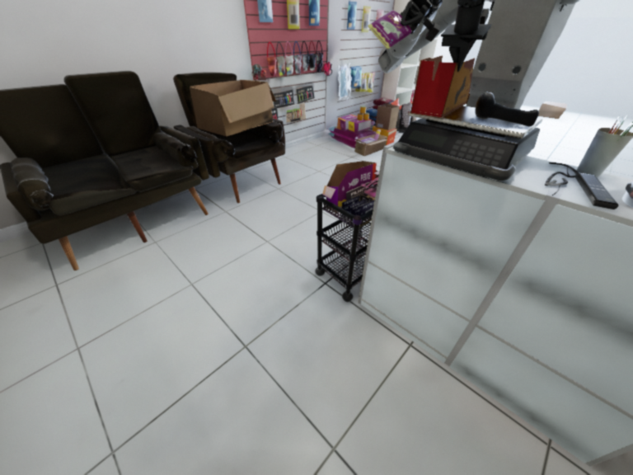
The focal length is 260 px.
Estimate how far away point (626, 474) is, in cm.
91.9
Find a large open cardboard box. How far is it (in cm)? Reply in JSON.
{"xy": [219, 101], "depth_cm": 184.4}
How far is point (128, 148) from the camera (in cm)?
194.5
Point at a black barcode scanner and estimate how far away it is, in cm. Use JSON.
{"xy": [483, 108], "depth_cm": 78.5}
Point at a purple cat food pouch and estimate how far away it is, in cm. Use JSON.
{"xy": [396, 32], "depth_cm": 84.8}
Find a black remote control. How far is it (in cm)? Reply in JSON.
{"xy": [597, 199], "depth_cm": 63.0}
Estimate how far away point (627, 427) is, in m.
0.79
